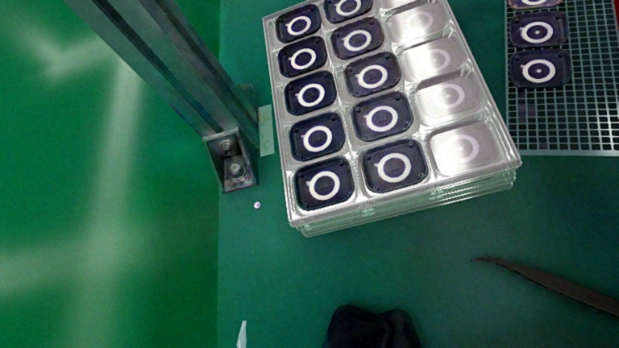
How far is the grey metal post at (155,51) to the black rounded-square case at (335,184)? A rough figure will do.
Around 0.15 m
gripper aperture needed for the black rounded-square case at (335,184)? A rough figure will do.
Around 0.04 m
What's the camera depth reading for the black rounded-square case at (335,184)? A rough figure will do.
Around 0.31 m
